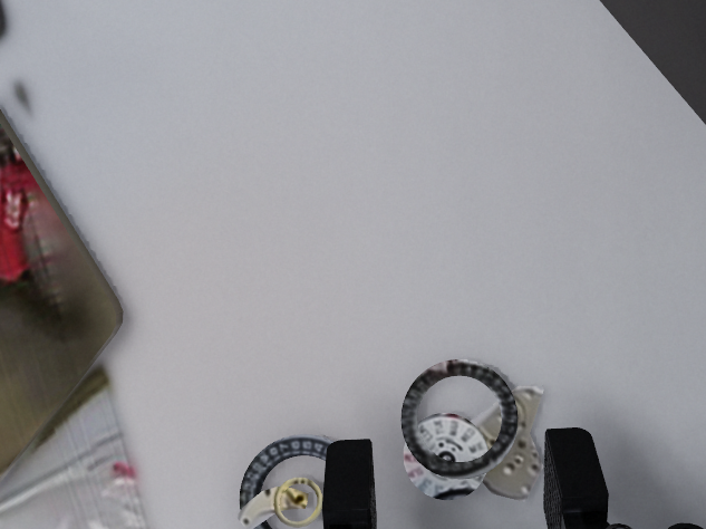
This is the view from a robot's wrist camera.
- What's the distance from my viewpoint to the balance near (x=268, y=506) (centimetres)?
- 20.2 cm
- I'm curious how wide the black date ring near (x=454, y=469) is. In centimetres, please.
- 2.3 cm
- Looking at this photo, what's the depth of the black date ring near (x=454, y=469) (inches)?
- 7.9 in
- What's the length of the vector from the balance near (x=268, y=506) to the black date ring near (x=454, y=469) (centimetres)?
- 3.8 cm
